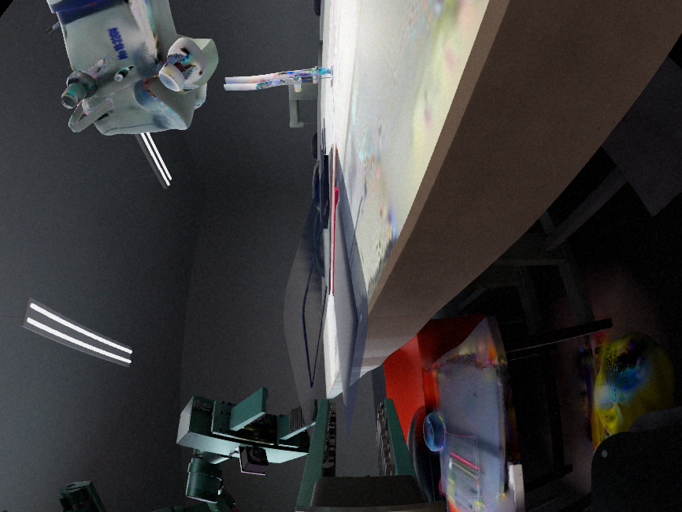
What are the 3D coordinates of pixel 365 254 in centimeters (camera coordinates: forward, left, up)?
(13.1, -1.1, 0.1)

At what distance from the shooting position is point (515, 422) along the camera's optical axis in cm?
41.3

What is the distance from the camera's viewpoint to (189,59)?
0.544 ft

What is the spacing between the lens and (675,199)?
356mm

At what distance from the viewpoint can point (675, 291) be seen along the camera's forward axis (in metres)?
0.36

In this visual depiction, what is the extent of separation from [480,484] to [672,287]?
63.6 centimetres

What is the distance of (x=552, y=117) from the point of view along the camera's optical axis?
4.0 centimetres

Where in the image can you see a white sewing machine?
(142, 56)

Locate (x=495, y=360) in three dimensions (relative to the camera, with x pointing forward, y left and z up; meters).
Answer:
(0.475, -0.287, -0.191)

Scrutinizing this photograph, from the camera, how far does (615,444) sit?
0.23 m

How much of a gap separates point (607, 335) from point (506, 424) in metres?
0.49

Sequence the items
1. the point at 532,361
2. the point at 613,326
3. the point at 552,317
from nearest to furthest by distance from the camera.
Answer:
the point at 613,326, the point at 552,317, the point at 532,361

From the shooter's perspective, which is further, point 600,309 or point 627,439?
point 600,309

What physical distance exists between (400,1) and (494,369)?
56.9 cm

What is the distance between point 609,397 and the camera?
459mm

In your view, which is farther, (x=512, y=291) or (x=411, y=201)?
(x=512, y=291)

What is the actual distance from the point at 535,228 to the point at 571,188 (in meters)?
0.23

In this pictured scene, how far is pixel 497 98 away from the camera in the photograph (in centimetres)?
3.9
